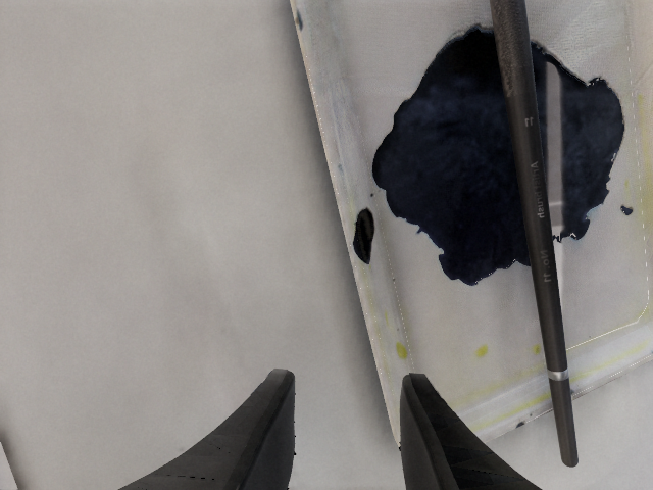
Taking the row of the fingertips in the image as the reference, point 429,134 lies above it.
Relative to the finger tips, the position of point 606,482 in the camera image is lower.
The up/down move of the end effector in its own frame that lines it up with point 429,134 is 6.7 cm up.
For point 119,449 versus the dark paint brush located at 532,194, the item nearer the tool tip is point 119,449.
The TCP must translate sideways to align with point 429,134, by 3.3 cm to the right.
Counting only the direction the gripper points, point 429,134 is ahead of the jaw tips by 10.4 cm.
